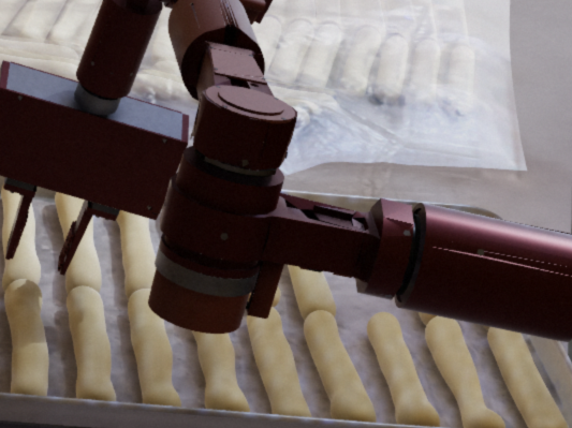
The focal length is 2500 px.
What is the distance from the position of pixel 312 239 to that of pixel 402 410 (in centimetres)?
38.5

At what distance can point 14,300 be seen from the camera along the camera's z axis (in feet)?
6.90

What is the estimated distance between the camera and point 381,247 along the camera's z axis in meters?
1.66

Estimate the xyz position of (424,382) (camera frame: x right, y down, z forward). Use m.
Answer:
(0.117, 0.143, 2.119)

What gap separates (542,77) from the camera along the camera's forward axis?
290.8 cm

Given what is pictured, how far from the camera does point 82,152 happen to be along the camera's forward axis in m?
2.06

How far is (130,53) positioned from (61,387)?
275 mm

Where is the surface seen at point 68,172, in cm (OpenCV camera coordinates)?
(-18.0, -3.5, 206.6)

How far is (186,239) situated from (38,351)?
40.0cm

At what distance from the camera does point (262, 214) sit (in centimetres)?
165.1

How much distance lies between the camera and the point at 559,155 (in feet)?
8.81

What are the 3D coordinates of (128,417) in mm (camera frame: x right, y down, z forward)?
(-123, 159, 1955)

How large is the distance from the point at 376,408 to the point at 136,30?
369 mm

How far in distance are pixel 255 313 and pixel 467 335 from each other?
0.55 m

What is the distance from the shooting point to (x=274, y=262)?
5.534ft

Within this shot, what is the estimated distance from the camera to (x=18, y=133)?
204.4 cm

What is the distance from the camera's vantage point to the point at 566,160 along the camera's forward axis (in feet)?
8.77
